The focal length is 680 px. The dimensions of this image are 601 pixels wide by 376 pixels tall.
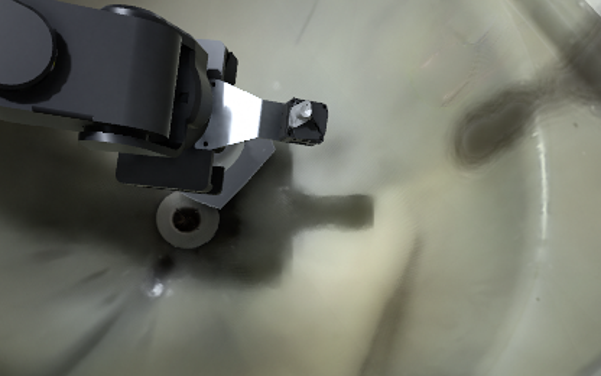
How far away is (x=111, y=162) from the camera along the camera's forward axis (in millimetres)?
584

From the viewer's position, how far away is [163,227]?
1.908 feet

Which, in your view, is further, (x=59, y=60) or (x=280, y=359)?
(x=280, y=359)

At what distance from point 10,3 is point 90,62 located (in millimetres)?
45

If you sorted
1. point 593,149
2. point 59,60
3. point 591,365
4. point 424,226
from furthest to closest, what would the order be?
point 424,226 > point 593,149 > point 591,365 > point 59,60

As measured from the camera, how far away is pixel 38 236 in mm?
531

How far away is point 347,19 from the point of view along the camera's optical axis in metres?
0.573

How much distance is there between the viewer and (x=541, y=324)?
0.411m

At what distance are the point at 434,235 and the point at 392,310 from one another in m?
0.066

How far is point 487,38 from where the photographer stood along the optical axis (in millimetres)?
499

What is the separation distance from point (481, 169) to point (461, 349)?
13.9 centimetres

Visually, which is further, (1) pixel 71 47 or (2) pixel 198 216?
(2) pixel 198 216

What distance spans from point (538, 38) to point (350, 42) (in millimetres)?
160

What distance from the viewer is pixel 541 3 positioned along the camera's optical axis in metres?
0.470

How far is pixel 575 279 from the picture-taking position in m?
0.424

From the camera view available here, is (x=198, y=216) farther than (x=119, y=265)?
Yes

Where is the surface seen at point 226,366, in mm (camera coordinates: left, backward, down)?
(56, -506, 134)

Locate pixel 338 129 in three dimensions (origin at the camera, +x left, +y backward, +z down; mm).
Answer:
(-33, -591, -51)

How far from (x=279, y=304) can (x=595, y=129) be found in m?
0.266

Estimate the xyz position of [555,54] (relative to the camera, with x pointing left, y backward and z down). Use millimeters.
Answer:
(-175, -474, -92)

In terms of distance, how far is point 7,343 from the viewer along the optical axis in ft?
1.519

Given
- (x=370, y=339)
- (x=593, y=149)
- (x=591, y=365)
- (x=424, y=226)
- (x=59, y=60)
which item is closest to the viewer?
(x=59, y=60)

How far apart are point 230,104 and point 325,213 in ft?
0.559
